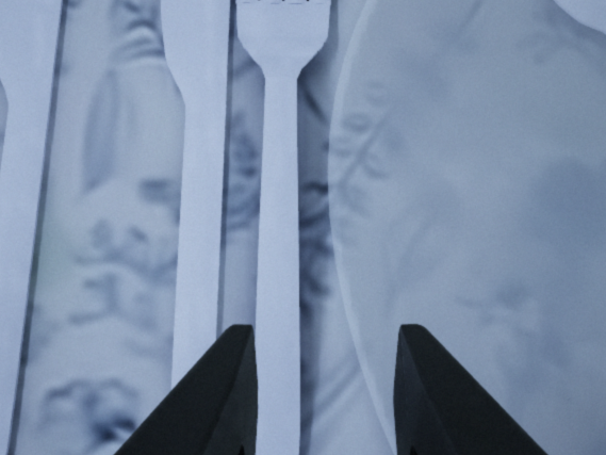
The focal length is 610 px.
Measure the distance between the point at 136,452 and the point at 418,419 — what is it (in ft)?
0.097

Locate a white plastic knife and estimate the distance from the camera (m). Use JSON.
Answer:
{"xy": [185, 22], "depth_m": 0.166}

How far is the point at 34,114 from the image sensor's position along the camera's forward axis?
0.524ft

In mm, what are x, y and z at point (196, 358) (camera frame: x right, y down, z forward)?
(-25, 31, 145)

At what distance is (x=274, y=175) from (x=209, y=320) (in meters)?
0.038

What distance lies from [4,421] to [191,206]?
2.57 inches

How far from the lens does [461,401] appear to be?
0.056 meters

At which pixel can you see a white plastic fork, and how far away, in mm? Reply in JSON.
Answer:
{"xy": [273, 48], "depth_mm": 161}

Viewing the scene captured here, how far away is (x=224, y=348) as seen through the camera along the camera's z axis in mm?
70

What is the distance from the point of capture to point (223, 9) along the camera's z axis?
0.550 feet

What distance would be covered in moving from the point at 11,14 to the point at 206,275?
0.090m

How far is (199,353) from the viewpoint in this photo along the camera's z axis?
0.145 m

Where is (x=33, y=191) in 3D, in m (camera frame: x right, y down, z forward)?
(-0.068, -0.009, 0.155)

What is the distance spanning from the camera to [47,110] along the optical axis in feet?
0.526

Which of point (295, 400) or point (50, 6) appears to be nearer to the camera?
point (295, 400)

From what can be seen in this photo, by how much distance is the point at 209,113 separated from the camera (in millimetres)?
160

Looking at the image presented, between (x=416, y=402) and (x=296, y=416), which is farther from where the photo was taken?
(x=296, y=416)

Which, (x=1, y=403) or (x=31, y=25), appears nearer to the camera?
(x=1, y=403)

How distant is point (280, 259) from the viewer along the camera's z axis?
14.4 cm
